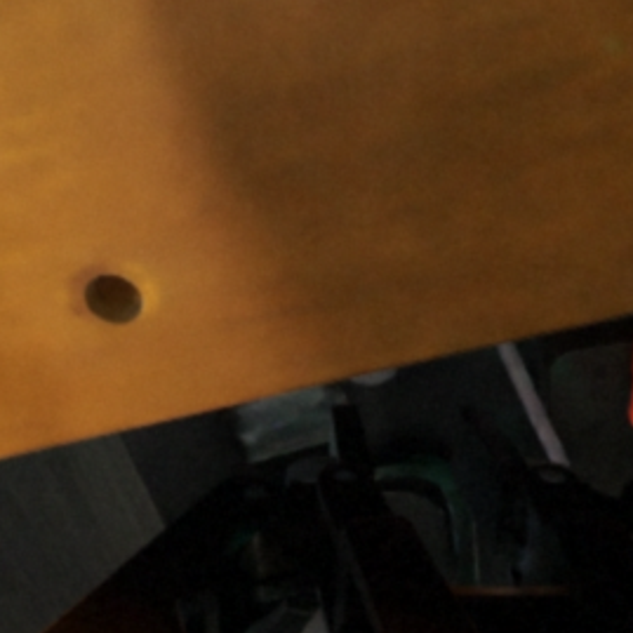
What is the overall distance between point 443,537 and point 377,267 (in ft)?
0.68

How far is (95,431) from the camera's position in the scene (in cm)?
9.8

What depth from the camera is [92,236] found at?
0.08m

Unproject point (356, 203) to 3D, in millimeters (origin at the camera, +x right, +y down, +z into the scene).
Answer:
(5, -14, 79)

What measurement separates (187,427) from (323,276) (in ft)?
0.53

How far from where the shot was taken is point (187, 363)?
9.1cm

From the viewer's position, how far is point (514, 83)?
0.237 feet

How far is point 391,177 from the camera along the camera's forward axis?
0.254ft

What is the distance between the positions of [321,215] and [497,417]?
0.17 metres

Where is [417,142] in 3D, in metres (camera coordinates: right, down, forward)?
(0.012, -0.020, 0.075)

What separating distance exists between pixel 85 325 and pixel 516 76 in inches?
2.48

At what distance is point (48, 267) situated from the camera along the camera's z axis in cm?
8.2

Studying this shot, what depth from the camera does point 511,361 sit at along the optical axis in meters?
0.19

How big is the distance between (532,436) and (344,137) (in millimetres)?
194

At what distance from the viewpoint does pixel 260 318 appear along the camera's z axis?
0.09m

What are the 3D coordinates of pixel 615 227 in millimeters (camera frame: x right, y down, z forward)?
(38, -11, 82)

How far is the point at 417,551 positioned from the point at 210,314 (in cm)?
4.7

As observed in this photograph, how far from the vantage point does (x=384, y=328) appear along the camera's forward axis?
8.9 centimetres
